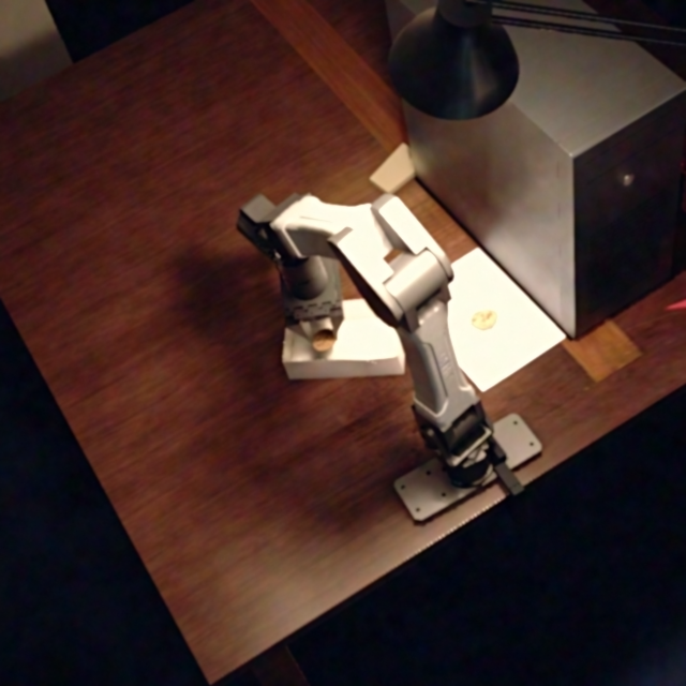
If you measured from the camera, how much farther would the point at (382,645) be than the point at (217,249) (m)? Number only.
0.36
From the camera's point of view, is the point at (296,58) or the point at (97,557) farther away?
point at (97,557)
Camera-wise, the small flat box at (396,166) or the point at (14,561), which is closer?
small flat box at (396,166)
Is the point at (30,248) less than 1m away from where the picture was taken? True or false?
false
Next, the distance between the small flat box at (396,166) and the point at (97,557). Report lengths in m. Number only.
1.09
